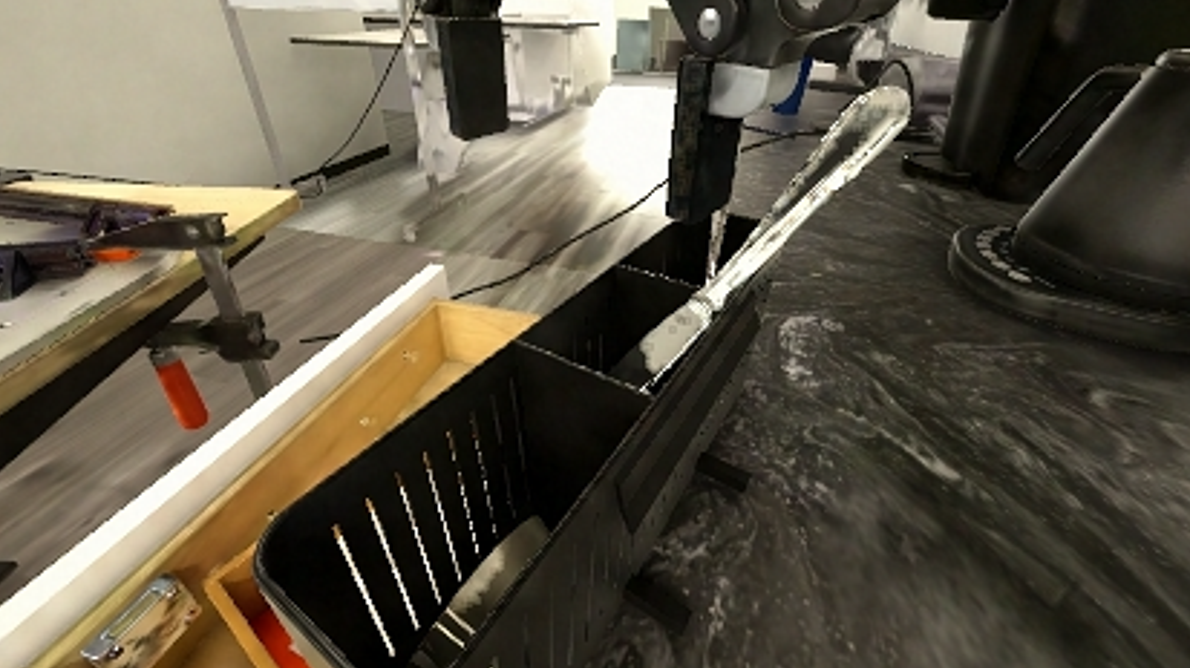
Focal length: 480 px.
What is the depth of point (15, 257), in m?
0.346
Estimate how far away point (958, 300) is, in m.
0.420
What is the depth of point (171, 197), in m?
0.543
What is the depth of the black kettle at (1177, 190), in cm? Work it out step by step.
Actual size ≈ 17.1 cm
Opposite edges: (1177, 69), (1177, 313)
Size in the image = 313 − 69 = 244 px
Distance from the camera = focal length × actual size / size in the image = 480 × 17.1 / 244 = 33.6 cm
